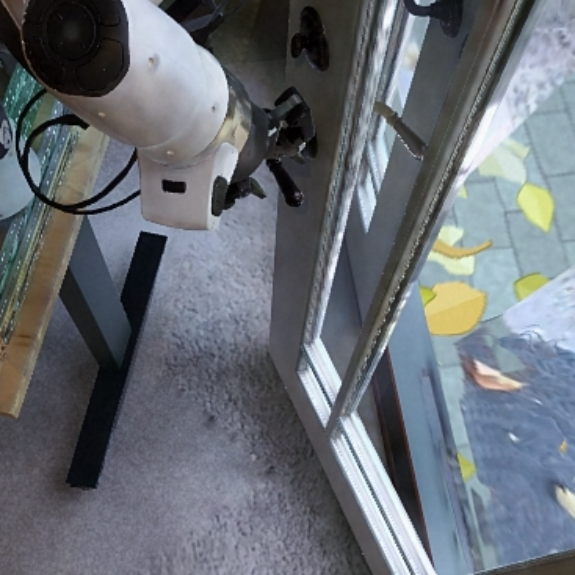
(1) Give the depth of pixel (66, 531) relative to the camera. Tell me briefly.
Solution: Pixel (66, 531) is at a depth of 1.5 metres.
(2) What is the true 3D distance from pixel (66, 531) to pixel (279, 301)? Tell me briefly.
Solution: Between pixel (66, 531) and pixel (279, 301), the distance is 0.7 metres.
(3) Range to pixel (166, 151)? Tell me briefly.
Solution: The camera is separated from pixel (166, 151) by 0.6 metres.
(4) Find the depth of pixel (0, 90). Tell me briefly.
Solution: The distance from the camera to pixel (0, 90) is 1.2 metres.
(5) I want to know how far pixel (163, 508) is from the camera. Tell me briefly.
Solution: Seen from the camera, pixel (163, 508) lies at a depth of 1.6 metres.
